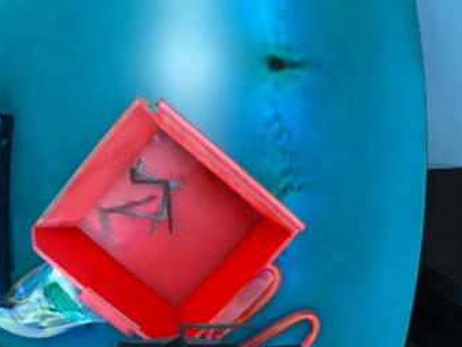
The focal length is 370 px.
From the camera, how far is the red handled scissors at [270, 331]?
Its depth is about 27.0 centimetres.
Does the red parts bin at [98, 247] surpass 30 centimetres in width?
No.
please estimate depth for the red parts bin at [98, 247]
It's about 26.4 centimetres away.
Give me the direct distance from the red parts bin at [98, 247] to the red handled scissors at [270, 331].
Straight line: 15.5 centimetres.
